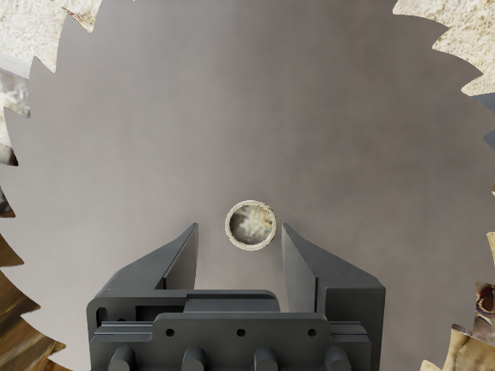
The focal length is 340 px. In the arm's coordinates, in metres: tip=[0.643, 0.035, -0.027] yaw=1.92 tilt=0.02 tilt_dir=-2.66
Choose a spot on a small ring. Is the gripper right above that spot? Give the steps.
Small ring: pixel (241, 204)
Spot straight below the gripper: (240, 225)
Error right in the image ≈ 0.000 m
Error up in the image ≈ 0.014 m
Image right, in the arm's axes = (cos(yaw), sin(yaw)) = (cos(1.92), sin(1.92)) = (-0.342, 0.940)
Image up, in the arm's axes = (-sin(yaw), cos(yaw)) = (-0.940, -0.342)
Move = error right · image right + error up · image up = 0.000 · (-0.342, 0.940) + 0.014 · (-0.940, -0.342) = (-0.013, -0.005) m
Target = tip + move = (0.643, 0.035) + (-0.013, -0.005) = (0.630, 0.030) m
Length of the move = √((-0.013)² + (-0.005)²) = 0.014 m
Lined up (within 0.02 m)? 0.014 < 0.02, so yes
